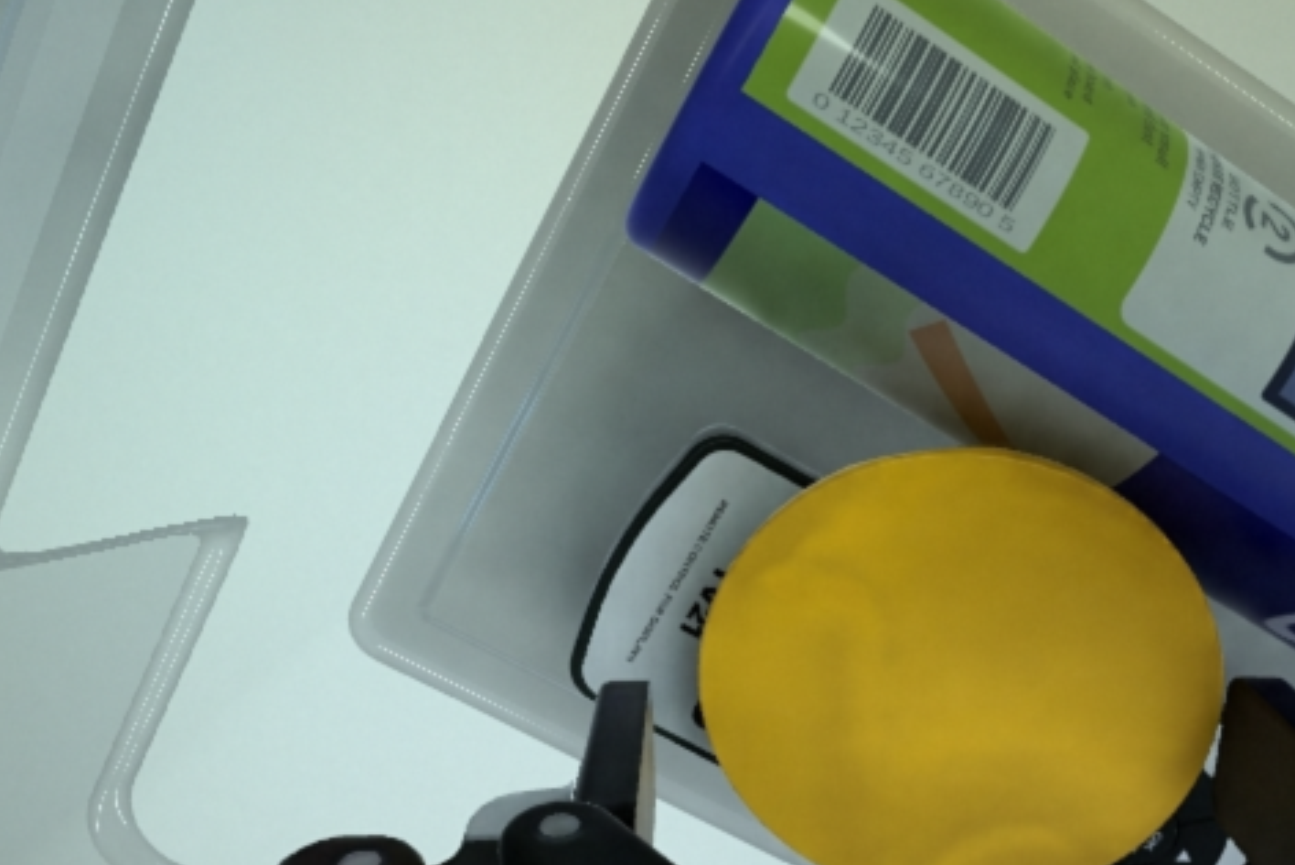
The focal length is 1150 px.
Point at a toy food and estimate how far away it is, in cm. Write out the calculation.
Location: (851, 687)
Opposite edges: (700, 675), (1222, 675)
Span in pixels = 1222 - 700 = 522 px
Actual span ≈ 7.2 cm
Depth = focal length * actual span / span in pixels = 1150 * 7.2 / 522 = 15.9 cm
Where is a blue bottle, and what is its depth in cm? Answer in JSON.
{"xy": [1011, 325], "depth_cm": 14.2}
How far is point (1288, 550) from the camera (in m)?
0.156
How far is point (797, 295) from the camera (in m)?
0.147
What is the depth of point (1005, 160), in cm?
13.5
